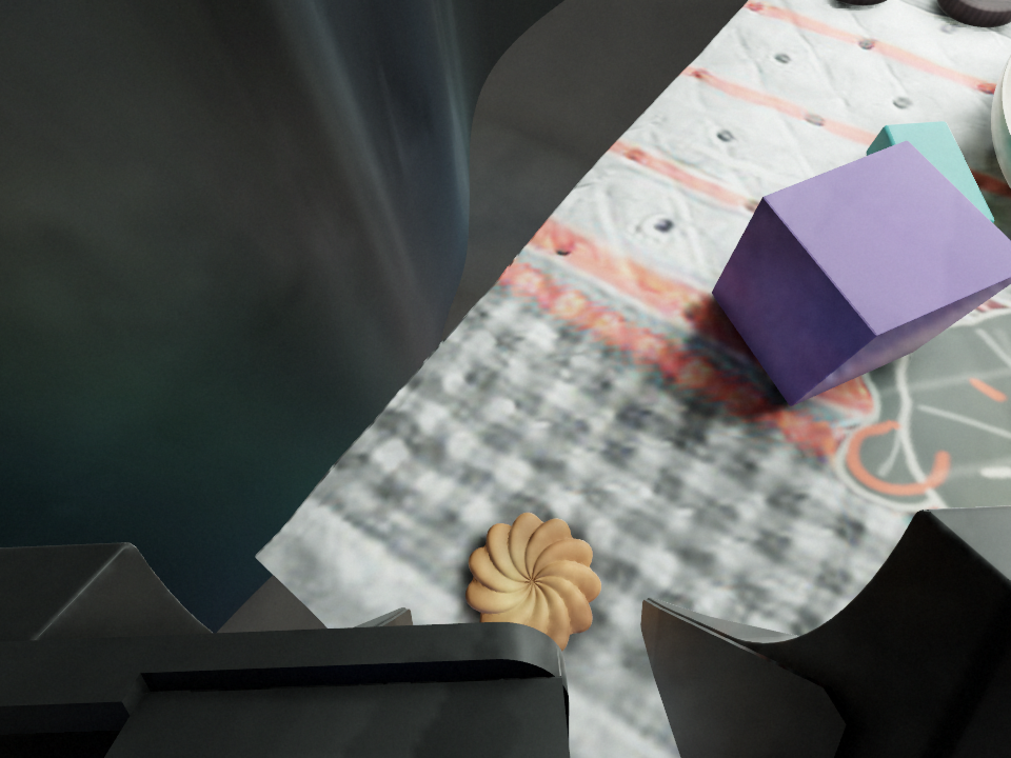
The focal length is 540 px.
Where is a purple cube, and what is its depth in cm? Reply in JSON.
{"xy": [806, 264], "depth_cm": 17.6}
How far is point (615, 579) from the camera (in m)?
0.194
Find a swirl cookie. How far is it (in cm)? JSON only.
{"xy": [513, 570], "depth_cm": 18.9}
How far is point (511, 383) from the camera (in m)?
0.226
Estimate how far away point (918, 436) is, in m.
0.209
